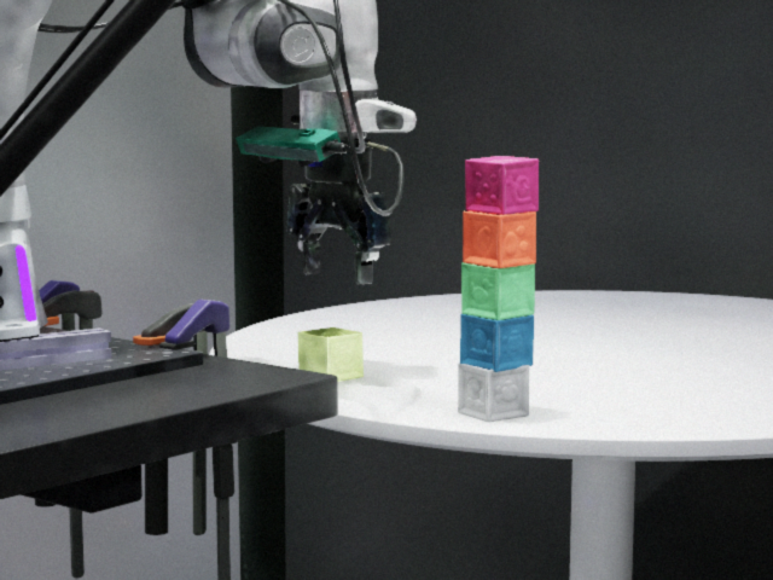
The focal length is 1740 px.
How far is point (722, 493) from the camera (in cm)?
284.1
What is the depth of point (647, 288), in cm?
288.9
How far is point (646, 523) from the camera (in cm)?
294.3
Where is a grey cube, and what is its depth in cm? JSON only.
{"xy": [476, 390], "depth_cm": 179.6}
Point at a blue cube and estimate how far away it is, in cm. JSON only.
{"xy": [515, 334], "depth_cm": 178.9}
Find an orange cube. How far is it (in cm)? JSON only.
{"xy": [504, 249], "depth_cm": 176.1}
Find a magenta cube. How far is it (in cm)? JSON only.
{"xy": [519, 178], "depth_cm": 176.4}
